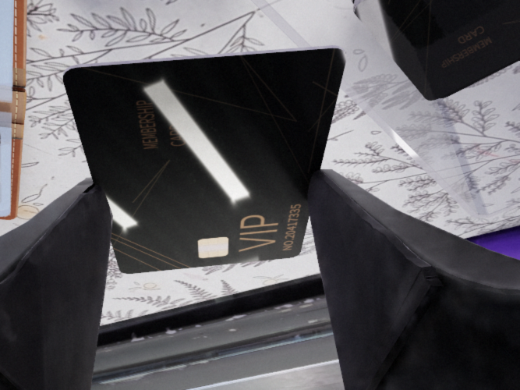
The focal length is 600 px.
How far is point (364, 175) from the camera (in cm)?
28.3
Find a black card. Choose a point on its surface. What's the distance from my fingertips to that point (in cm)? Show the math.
Where the fingertips would meet: pixel (208, 165), depth ≈ 14.4 cm
Black card: pixel (246, 150), depth ≈ 13.6 cm
Forward = object depth - fingertip depth = 13.6 - 14.4 = -0.8 cm
Right of the fingertips ≈ 0.9 cm
Down from the fingertips ≈ -0.3 cm
Total distance = √(forward² + right² + down²) = √((-0.8)² + 0.9² + (-0.3)²) = 1.2 cm
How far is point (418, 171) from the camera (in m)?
0.284
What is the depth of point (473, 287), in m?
0.070
